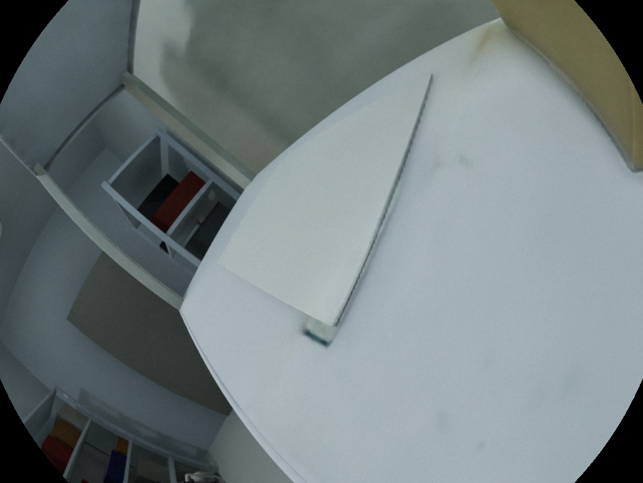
The depth of the flat white panel at [333, 181] is 7.4 inches.
Pixel [345, 219] is at a depth of 5.7 inches.
Pixel [311, 301] has a depth from the camera of 4.9 inches.
The nearer to the camera, of pixel [288, 207] and pixel [410, 133], is pixel [410, 133].
In camera coordinates, pixel [340, 203] has a depth of 6.3 inches.
Relative to the camera, pixel [208, 245] sits at a depth of 45.9 inches.
Pixel [288, 284] lies at roughly 6.0 inches from the camera.
